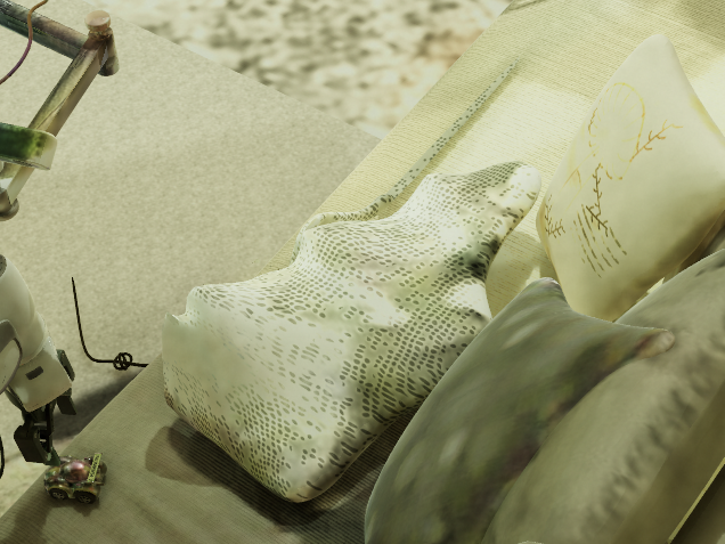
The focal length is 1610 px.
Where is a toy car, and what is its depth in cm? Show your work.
Position in the image: (64, 486)
Edges: (46, 471), (102, 479)
Span in the image = √((102 - 46)² + (479 - 471)²) = 57 px
Real span ≈ 7.7 cm
Distance = focal length × real span / span in the image = 1610 × 7.7 / 57 = 217.5 cm
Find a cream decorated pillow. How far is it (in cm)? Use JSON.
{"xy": [656, 188], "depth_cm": 208.0}
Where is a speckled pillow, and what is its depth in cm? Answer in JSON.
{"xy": [328, 335], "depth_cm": 215.2}
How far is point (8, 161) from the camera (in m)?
1.553
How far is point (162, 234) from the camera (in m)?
3.025
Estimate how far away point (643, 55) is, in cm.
214.4
